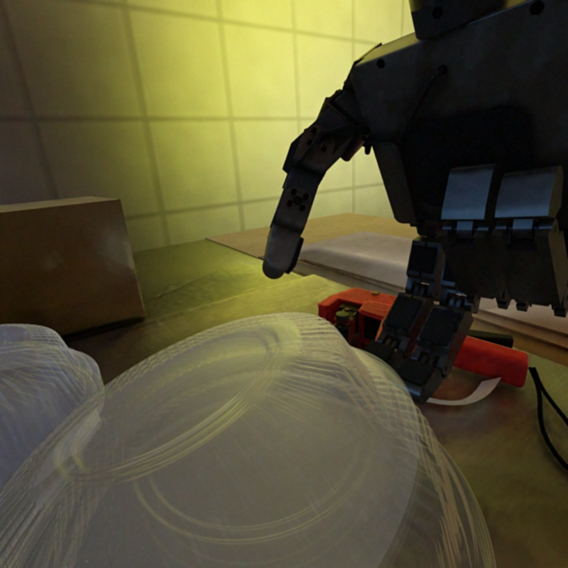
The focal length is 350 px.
Looking at this photo, is the cardboard sheet located at (561, 344) farther from the camera than the spot at (97, 246)?
Answer:
No.
What's the range from the camera to the spot at (48, 305)?
Answer:
45.2 cm.
Estimate, in the real 3D scene, the distance from the cardboard sheet located at (561, 344) to the spot at (97, 246).
Answer:
59.4 cm.
Quick check: how far is the spot at (521, 451) from the spot at (501, 502)?
Answer:
5.2 cm.
Could you check if the spot at (547, 375) is closer to the camera than 60 cm?
Answer:
Yes.
Measure the straight-line distance from the spot at (48, 305) to the spot at (547, 375).
Answer:
57.1 cm.
Find the distance between the spot at (501, 502) and the camera.
Answer:
21.6 cm.
Relative to the camera, is the spot at (521, 451) nearer than the spot at (317, 295)?
Answer:
Yes.
